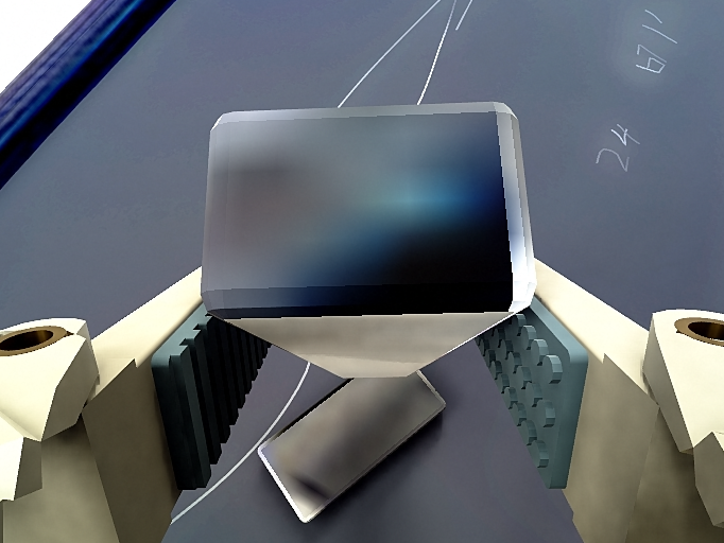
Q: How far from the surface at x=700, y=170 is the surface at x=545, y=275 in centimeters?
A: 40.3 cm
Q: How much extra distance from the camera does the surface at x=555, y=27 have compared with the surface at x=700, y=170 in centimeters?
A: 6.3 cm
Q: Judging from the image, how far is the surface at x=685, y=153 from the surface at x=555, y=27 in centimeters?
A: 17.0 cm
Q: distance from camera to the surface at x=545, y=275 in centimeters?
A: 6.9 cm
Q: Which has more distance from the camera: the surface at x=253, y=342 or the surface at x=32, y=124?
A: The surface at x=32, y=124
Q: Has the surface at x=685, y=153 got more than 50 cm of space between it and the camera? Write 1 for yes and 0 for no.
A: 0
